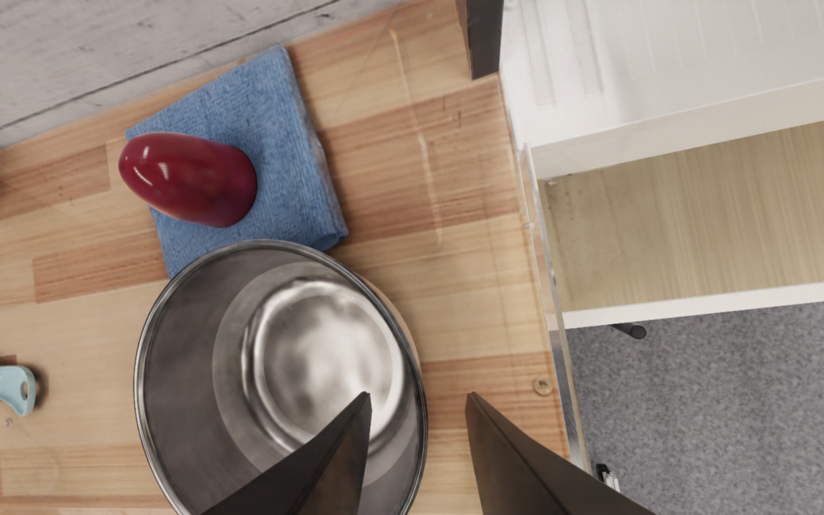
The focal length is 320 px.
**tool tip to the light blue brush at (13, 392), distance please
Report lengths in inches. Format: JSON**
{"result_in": 11.0}

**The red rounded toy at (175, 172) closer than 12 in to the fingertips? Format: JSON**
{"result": true}

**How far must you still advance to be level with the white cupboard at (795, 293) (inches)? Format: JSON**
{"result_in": 3.7}

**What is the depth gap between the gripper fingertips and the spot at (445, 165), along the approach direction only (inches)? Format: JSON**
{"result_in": 3.1}

